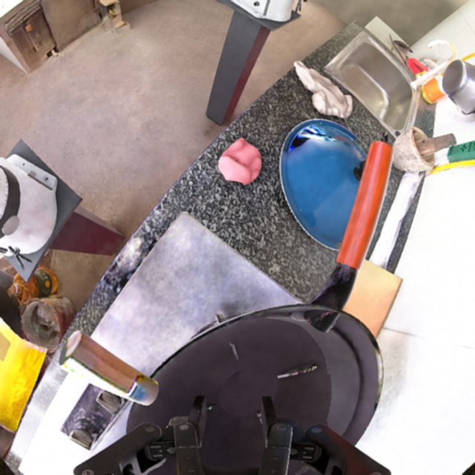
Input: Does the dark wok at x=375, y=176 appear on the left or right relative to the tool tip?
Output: right
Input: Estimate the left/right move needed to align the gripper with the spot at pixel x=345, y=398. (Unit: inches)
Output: right: 6.3 inches
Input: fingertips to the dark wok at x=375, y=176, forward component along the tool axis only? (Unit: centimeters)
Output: 5.8 centimeters
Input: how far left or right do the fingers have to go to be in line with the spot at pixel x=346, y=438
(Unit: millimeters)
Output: right: 162 millimeters
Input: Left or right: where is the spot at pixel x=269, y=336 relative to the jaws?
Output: right
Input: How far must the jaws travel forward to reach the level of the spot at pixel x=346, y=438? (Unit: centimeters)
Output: 11.2 centimeters
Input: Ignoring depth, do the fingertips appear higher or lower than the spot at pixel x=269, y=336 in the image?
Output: lower
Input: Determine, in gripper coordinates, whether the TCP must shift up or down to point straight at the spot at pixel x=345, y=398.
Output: down
